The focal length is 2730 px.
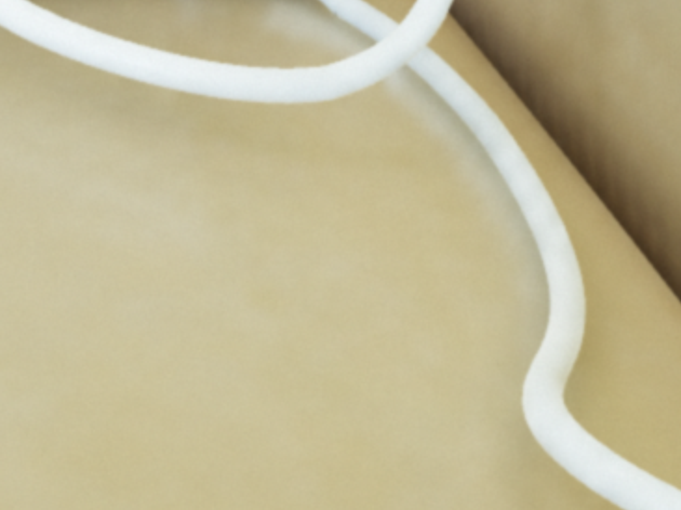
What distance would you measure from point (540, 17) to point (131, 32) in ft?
0.28

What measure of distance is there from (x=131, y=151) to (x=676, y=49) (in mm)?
85

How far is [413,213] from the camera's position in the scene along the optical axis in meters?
0.33

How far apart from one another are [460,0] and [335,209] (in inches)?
5.95

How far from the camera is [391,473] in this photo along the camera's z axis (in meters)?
0.26

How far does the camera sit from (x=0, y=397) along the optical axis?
248mm

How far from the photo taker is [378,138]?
360 mm

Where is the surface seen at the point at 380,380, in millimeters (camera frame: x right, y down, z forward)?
(4, 13, 278)

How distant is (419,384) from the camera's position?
11.07 inches

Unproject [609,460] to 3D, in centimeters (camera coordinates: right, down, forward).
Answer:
(2.5, 1.9, 24.9)

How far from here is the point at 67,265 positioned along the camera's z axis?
27.9 centimetres

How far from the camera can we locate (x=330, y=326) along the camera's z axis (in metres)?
0.29

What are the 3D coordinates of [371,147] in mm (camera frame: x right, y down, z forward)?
(4, -14, 354)

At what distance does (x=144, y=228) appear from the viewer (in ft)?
0.97

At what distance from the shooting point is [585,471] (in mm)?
250
